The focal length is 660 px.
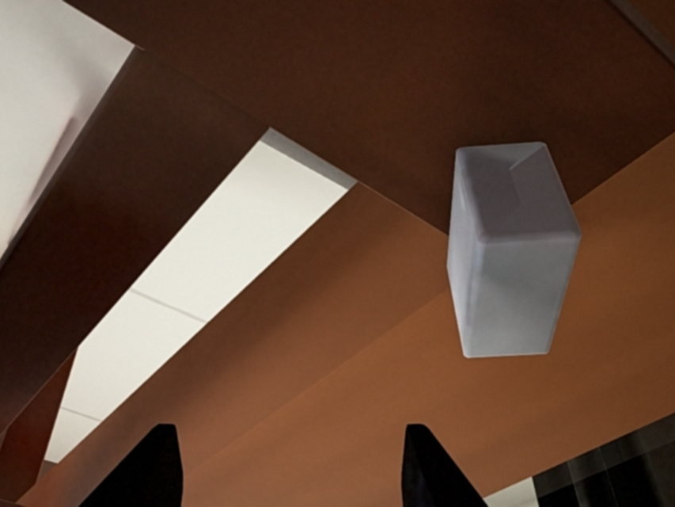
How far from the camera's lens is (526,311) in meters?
0.118

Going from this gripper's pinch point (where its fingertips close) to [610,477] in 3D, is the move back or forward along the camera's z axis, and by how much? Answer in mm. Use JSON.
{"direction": "forward", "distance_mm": 396}

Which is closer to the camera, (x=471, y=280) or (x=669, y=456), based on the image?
(x=471, y=280)

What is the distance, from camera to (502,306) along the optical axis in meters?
0.117

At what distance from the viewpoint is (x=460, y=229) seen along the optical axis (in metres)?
0.123

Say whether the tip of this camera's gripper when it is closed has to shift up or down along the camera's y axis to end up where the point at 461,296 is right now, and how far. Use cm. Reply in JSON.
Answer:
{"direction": "up", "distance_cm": 2.4}

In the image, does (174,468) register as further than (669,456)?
No

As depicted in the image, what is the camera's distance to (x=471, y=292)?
115mm

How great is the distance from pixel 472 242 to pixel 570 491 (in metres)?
0.505

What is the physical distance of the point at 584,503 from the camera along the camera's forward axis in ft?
1.687

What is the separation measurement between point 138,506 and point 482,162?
0.078 meters

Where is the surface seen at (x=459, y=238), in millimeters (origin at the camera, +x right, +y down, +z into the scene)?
(23, -3, 125)

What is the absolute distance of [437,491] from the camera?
85 millimetres

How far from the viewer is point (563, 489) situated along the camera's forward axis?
0.551m

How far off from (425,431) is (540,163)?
0.051m

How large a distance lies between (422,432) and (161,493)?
40mm

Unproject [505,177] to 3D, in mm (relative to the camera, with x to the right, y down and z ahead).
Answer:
(29, -13, 115)

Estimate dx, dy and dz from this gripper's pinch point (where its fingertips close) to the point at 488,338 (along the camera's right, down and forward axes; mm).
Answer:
(36, -17, 14)

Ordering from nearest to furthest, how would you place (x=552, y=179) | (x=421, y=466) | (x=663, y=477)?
(x=421, y=466) < (x=552, y=179) < (x=663, y=477)

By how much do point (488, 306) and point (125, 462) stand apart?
0.212 feet

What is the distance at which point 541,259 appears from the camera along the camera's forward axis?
10.8 cm

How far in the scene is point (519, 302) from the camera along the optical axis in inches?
4.57

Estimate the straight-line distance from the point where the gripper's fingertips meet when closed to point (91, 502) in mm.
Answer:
37

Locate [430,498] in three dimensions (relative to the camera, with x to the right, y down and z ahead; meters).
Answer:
(0.012, 0.031, 0.085)

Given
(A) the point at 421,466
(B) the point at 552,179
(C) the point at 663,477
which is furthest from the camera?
(C) the point at 663,477

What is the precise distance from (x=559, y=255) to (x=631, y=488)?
455mm

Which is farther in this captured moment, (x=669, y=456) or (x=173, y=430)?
(x=669, y=456)
